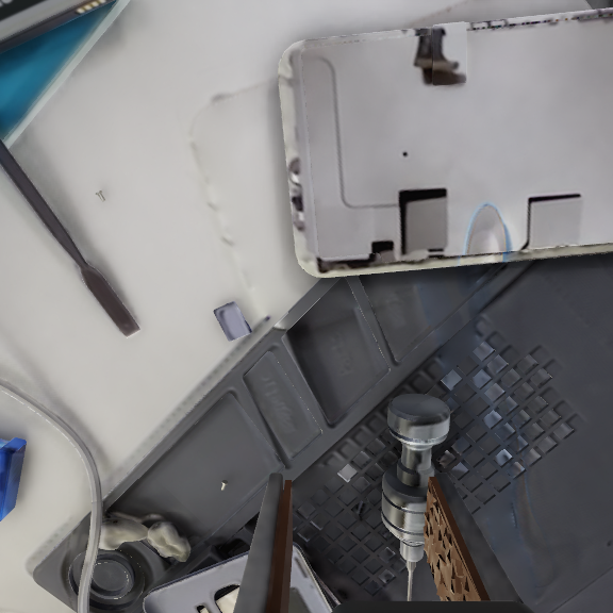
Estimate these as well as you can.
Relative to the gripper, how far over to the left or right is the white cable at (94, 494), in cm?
left by 10.4 centimetres
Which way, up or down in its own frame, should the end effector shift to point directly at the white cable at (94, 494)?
down
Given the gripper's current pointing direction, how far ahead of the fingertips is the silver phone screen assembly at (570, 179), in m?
0.037 metres
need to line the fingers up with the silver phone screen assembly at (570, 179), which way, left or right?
right
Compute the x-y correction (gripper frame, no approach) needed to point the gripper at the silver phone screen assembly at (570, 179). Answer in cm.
right by 7.4 centimetres, up by 10.1 centimetres
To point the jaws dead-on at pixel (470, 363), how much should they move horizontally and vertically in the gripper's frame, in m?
right by 0.048 metres, up by 0.032 metres
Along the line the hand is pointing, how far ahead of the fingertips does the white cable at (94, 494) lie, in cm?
4.1 centimetres
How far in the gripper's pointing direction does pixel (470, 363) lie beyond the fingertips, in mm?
47 millimetres
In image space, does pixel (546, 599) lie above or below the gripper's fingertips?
below
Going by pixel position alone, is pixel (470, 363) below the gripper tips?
no
